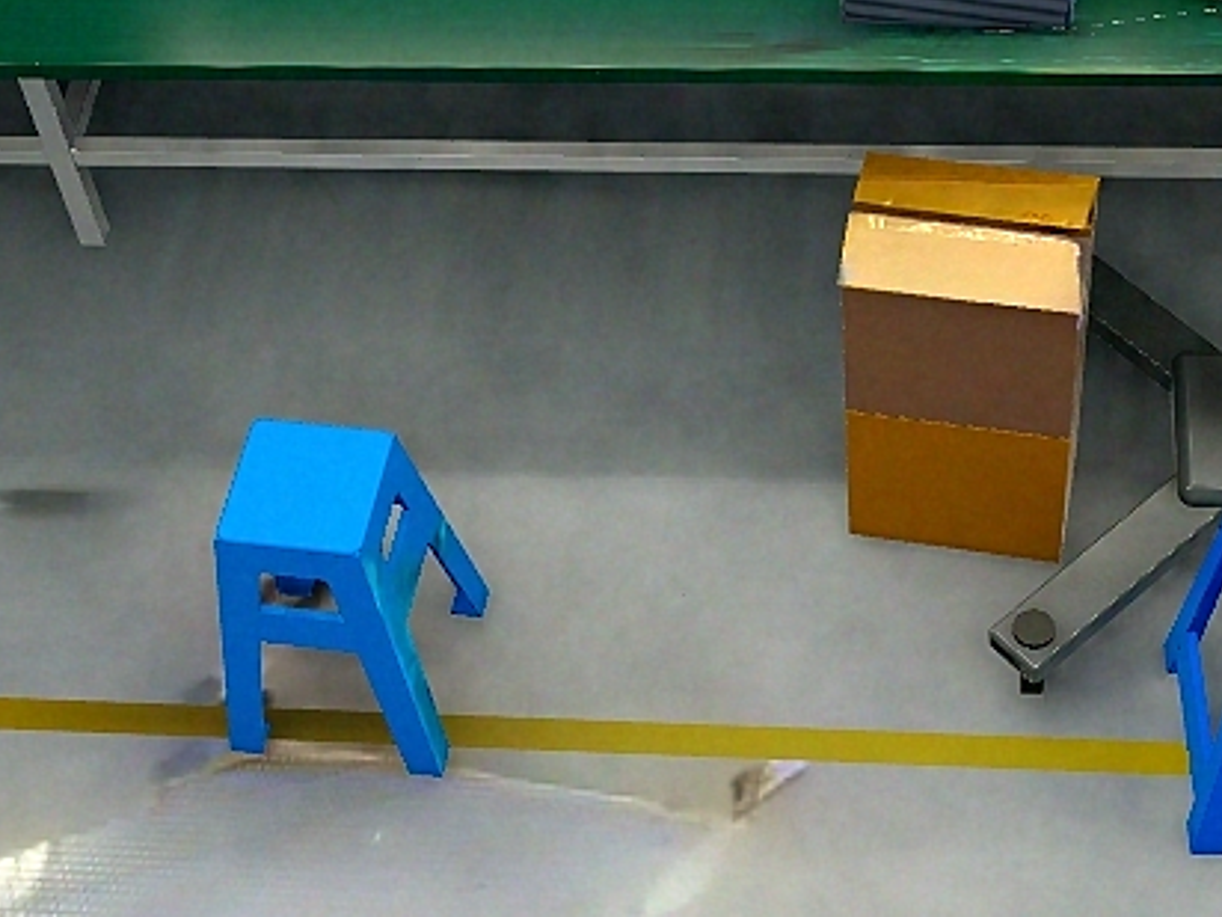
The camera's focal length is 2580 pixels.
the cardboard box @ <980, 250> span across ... 0.3 m
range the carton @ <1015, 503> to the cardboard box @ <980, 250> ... 0.5 m
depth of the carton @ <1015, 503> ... 3.5 m
